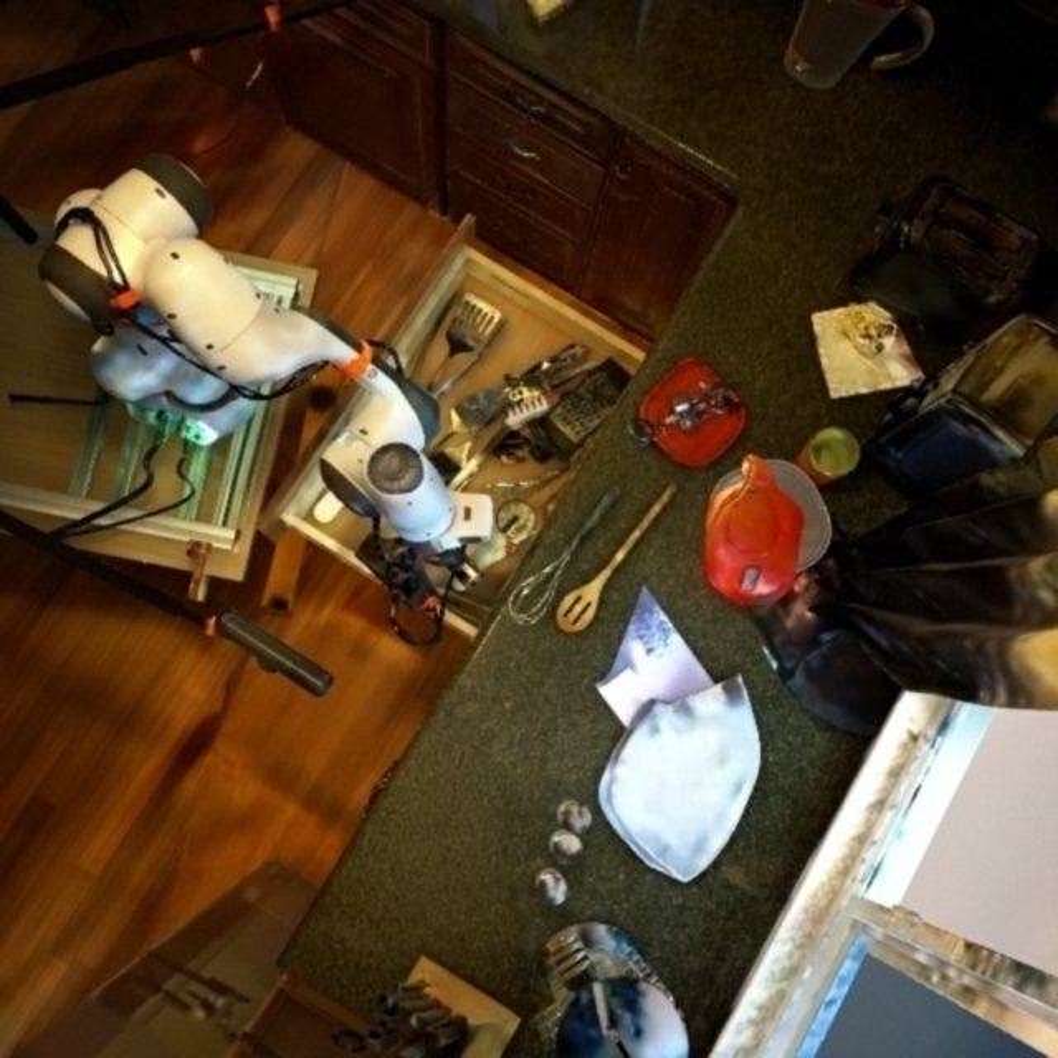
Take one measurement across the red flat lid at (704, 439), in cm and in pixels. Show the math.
Actual size ≈ 13.6 cm
Opposite edges: (662, 449), (740, 431)
Apparent size = sqrt((740 - 662)^2 + (449 - 431)^2) = 80 px
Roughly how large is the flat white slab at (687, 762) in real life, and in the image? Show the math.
Actual size ≈ 31.0 cm
Opposite edges: (640, 857), (729, 679)
Apparent size = sqrt((729 - 640)^2 + (857 - 679)^2) = 199 px
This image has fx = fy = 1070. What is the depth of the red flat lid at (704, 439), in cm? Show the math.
Depth = focal length * actual size / apparent size = 1070 * 13.6 / 80 = 181.9 cm
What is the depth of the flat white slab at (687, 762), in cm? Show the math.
Depth = focal length * actual size / apparent size = 1070 * 31.0 / 199 = 166.7 cm
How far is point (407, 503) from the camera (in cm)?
132.4
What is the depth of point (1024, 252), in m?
1.71
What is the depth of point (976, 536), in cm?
149.0
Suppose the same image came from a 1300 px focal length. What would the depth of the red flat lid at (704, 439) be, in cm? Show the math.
Depth = focal length * actual size / apparent size = 1300 * 13.6 / 80 = 221.0 cm
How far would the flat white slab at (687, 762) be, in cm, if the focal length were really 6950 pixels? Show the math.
Depth = focal length * actual size / apparent size = 6950 * 31.0 / 199 = 1082.7 cm
